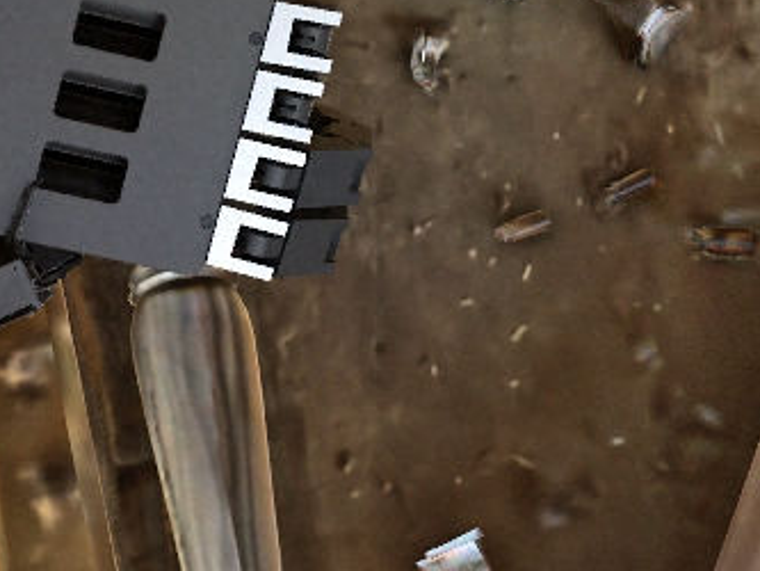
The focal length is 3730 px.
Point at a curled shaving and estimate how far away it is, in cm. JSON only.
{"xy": [726, 243], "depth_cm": 170.8}
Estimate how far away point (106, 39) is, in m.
1.496
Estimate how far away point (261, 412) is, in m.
1.644
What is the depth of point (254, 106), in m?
1.504
